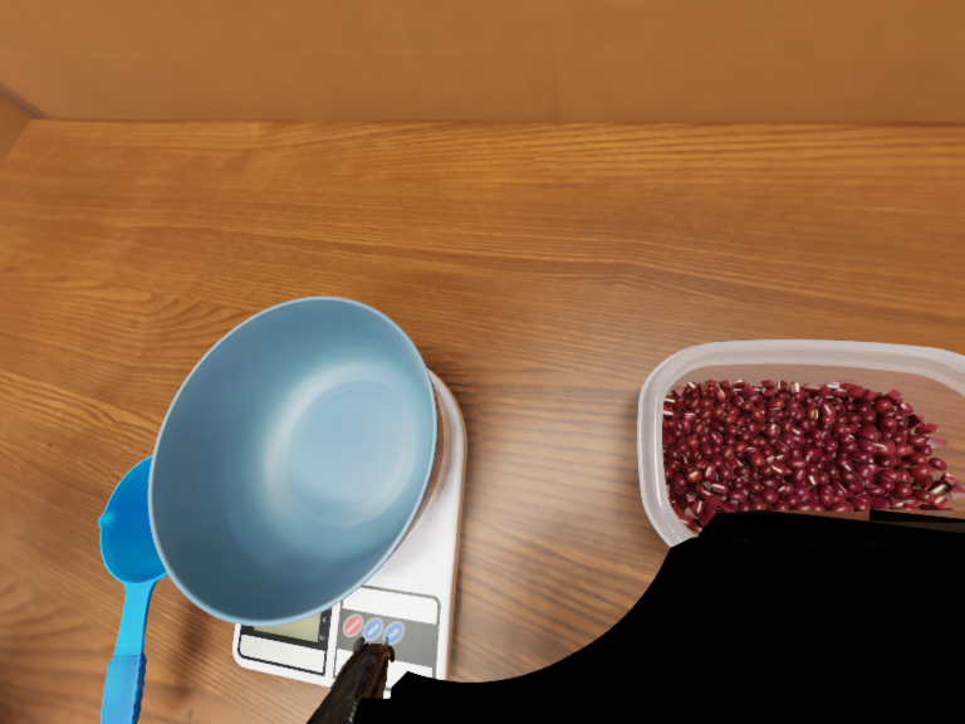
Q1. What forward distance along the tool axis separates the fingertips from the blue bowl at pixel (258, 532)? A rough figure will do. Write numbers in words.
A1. Twelve centimetres

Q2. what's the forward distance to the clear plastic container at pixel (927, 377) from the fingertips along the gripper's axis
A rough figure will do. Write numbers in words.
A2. Nine centimetres

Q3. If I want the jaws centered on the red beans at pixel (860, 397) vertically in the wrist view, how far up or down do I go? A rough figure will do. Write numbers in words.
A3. Four centimetres up

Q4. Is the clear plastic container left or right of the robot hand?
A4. Right

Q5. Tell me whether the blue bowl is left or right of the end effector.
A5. Left

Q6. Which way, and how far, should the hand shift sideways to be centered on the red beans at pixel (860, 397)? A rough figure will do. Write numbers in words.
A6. Twenty centimetres to the right

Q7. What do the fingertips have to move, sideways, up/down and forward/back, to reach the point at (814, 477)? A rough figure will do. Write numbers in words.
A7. Seventeen centimetres to the right, zero centimetres up, nine centimetres forward

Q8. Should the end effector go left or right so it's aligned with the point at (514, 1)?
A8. Right

